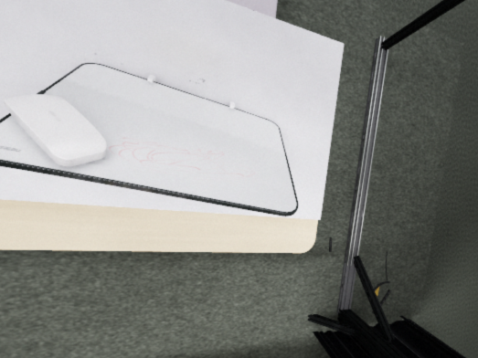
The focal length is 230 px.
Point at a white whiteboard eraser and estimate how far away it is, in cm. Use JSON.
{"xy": [57, 125], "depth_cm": 26.7}
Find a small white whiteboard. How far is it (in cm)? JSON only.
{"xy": [160, 117], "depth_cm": 40.1}
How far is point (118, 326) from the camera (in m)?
1.14
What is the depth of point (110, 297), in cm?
111.4
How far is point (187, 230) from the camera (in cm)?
56.8
